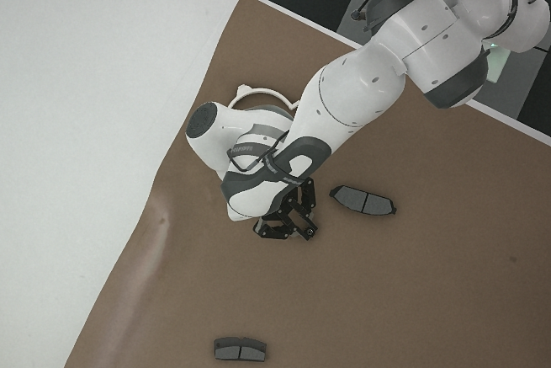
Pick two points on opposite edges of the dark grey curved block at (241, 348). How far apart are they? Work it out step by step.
Physical size ~ 8.9 cm
Edge pixels: (213, 347), (265, 350)
Size in the image = sqrt((265 - 213)**2 + (350 - 347)**2) = 52 px
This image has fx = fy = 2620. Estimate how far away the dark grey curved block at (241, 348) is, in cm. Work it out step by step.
Distance from the camera = focal length * physical size / size in the image = 2620 * 8.9 / 52 = 448.4 cm
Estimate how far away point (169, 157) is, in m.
4.493
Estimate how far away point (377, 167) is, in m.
4.492
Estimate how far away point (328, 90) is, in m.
3.969
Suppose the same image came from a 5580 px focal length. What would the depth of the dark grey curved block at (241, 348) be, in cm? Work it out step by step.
Distance from the camera = focal length * physical size / size in the image = 5580 * 8.9 / 52 = 955.0 cm
